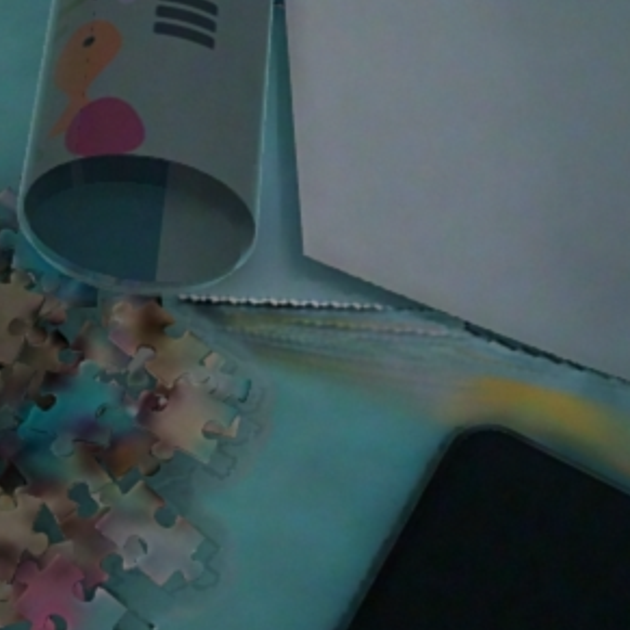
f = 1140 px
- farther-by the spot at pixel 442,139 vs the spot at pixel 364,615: 43 mm
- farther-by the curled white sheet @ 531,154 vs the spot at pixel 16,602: 45 mm
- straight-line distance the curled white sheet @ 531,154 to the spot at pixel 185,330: 85 mm
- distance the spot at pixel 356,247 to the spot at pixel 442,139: 38 mm
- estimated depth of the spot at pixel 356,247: 230 mm
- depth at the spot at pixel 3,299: 241 mm
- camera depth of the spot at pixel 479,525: 218 mm
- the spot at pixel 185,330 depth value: 248 mm
